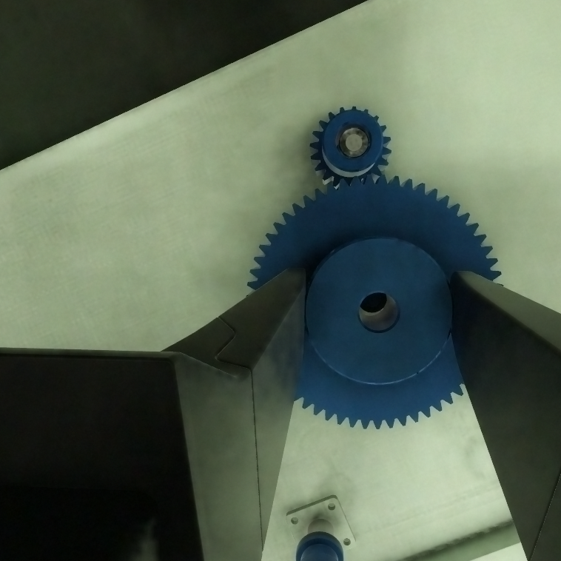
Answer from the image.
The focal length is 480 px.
Operator: Tell me the distance from the viewpoint to the small blue cylinder @ x=319, y=553. Roughly is fine. Tell me briefly.
Robot: Estimated at 5in.
Operator: The small blue cylinder @ x=319, y=553 to the large blue gear @ x=411, y=270, how far? Roughly is fine. Tell me briefly.
Robot: Close to 3in.
Operator: i need the depth for the large blue gear @ x=411, y=270
Roughly is fine. Tell me briefly.
Robot: About 4in from the camera.
Operator: At what distance from the camera does pixel x=275, y=140 appear? Roughly is fine. Tell me briefly.
Robot: Roughly 6in from the viewpoint.
